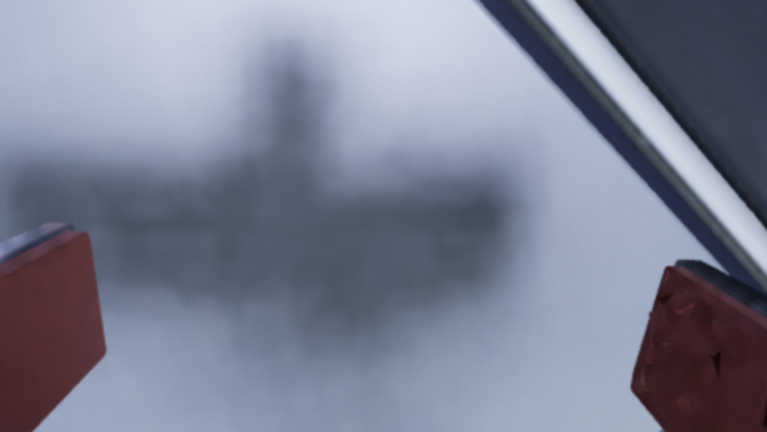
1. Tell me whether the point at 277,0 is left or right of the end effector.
left
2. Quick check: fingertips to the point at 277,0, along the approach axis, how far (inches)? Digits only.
3.1
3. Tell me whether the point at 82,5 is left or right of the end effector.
left
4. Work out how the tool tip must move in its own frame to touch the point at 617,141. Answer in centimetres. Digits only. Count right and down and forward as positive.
(8.2, -1.3, 10.4)
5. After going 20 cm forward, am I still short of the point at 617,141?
no
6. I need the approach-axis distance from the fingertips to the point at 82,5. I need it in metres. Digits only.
0.074
